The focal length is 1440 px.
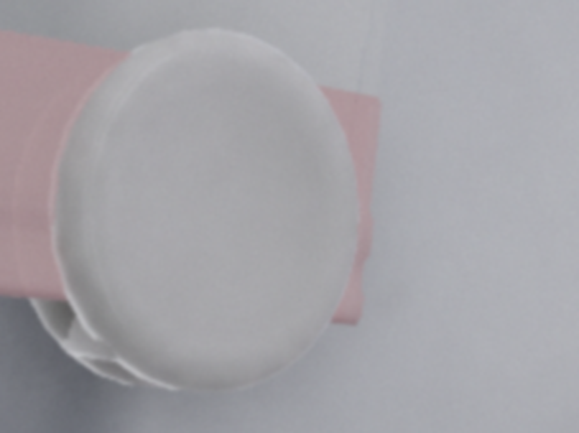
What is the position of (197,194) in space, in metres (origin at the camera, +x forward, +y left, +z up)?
(0.069, 0.004, 0.001)

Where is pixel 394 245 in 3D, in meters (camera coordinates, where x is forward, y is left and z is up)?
(0.113, -0.008, -0.002)

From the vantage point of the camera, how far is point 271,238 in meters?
0.071

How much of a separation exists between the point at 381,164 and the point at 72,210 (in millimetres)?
52

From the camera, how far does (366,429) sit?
10.7 cm

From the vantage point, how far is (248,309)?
70 mm

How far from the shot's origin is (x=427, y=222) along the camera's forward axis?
0.377 ft

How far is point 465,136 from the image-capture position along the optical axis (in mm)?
119

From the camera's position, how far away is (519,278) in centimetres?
11.8

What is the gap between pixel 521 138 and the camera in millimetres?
122

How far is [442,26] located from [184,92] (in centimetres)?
5.7

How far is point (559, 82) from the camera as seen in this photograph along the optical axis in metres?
0.126

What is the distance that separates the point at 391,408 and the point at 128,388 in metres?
0.021

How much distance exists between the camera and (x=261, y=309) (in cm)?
7.0

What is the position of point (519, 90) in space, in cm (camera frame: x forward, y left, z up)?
(12.4, -1.9, 1.1)
